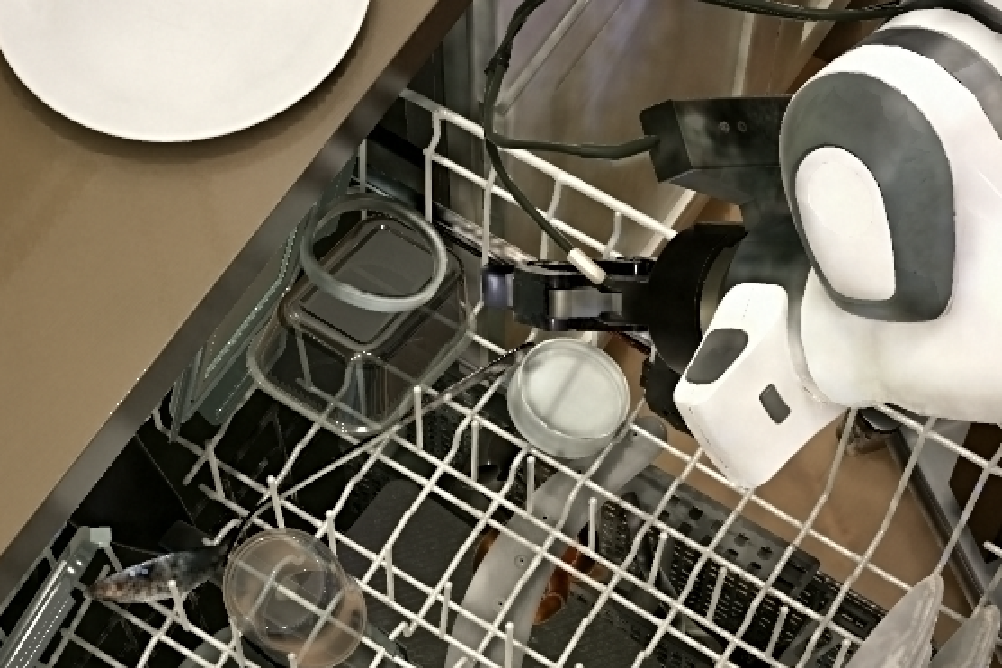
Does the ring at [423, 227] surpass 0.2 metres in width? Format: JSON

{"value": false}

